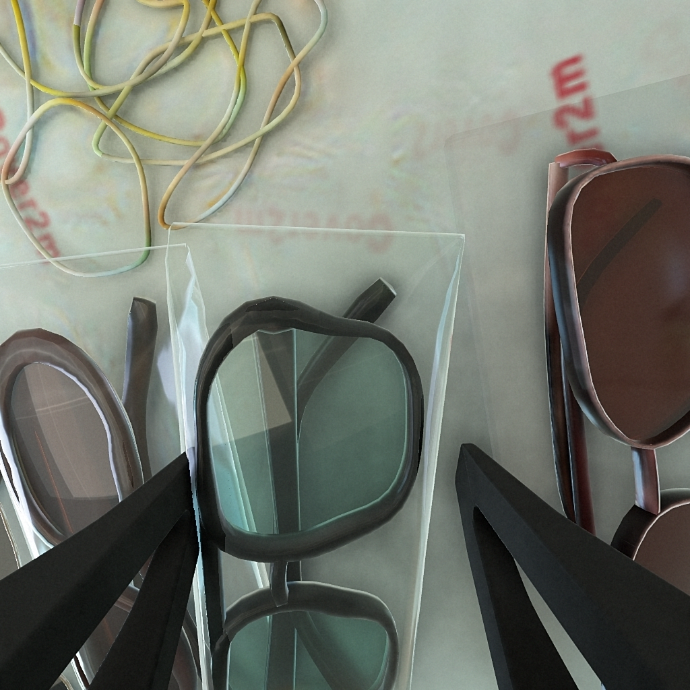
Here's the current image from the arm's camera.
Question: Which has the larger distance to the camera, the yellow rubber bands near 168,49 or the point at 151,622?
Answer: The yellow rubber bands near 168,49

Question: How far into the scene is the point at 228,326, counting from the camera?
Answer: Around 8.9 cm

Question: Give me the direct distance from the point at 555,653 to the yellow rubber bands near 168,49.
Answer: Around 16.6 cm

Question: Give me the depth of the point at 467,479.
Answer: Around 10.2 cm

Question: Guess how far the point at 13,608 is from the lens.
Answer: Around 5.4 cm

